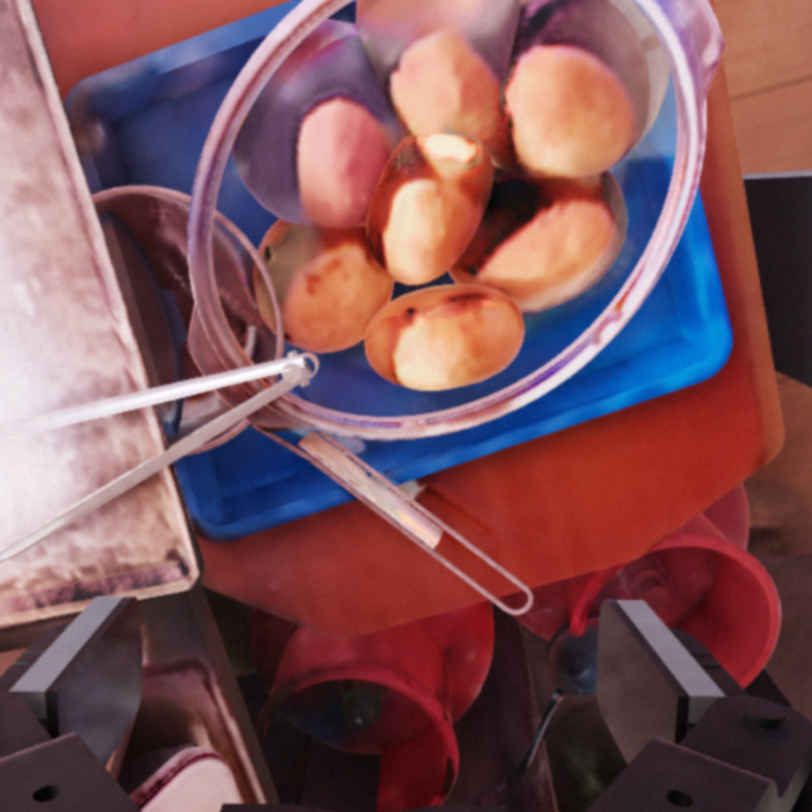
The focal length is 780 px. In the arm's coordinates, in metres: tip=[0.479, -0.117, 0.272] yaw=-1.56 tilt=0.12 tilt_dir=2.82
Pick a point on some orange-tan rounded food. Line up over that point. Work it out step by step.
Orange-tan rounded food: pixel (345, 291)
Where the gripper would land: (397, 349)
Offset right in the picture ~ -0.031 m
Offset up in the picture ~ 0.029 m
Picture right, in the arm's axes = (cos(yaw), sin(yaw)) = (cos(-1.56), sin(-1.56)) = (0.011, -1.000)
Picture up, in the arm's axes = (-sin(yaw), cos(yaw)) = (1.000, 0.011)
Move = offset right * picture right + offset up * picture up = -0.031 * (0.011, -1.000) + 0.029 * (1.000, 0.011) = (0.029, 0.031) m
Target = tip + move = (0.479, -0.117) + (0.029, 0.031) = (0.508, -0.086) m
Length of the move = sqrt(0.029**2 + 0.031**2) = 0.042 m
Lined up to begin with (within 0.02 m)? 0.042 >= 0.02, so no
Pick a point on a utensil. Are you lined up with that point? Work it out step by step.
Utensil: pixel (390, 506)
Where the gripper would land: (397, 349)
Offset right in the picture ~ -0.004 m
Offset up in the picture ~ -0.106 m
Picture right, in the arm's axes = (cos(yaw), sin(yaw)) = (cos(-1.56), sin(-1.56)) = (0.011, -1.000)
Picture up, in the arm's axes = (-sin(yaw), cos(yaw)) = (1.000, 0.011)
Move = offset right * picture right + offset up * picture up = -0.004 * (0.011, -1.000) + (-0.106) * (1.000, 0.011) = (-0.106, 0.003) m
Target = tip + move = (0.479, -0.117) + (-0.106, 0.003) = (0.373, -0.114) m
Length of the move = sqrt((-0.106)**2 + 0.003**2) = 0.106 m
Lined up (within 0.02 m)? 0.106 >= 0.02, so no
